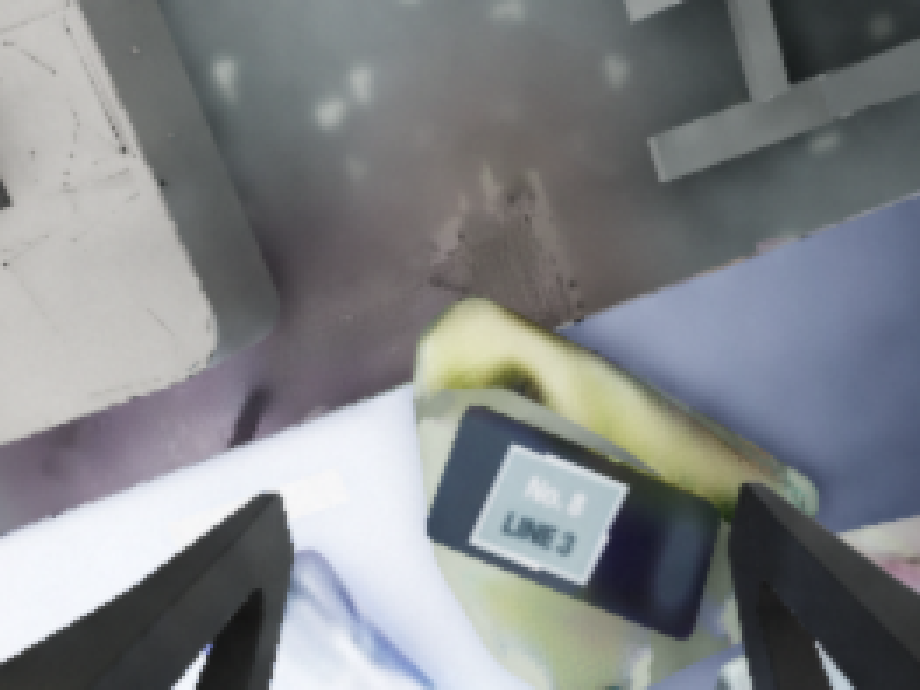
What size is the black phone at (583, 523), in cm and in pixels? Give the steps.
Physical size ≈ 14.4 cm
Edges: (445, 468), (706, 573)
Size in the image = √((706 - 445)² + (573 - 468)²) = 281 px
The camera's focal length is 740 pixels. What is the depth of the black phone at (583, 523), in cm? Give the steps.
Distance = focal length · physical size / size in the image = 740 · 14.4 / 281 = 37.9 cm
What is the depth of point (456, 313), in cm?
36.2
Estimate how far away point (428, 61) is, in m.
0.817
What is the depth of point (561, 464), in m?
0.372
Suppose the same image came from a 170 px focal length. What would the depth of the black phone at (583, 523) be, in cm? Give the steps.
Distance = focal length · physical size / size in the image = 170 · 14.4 / 281 = 8.7 cm
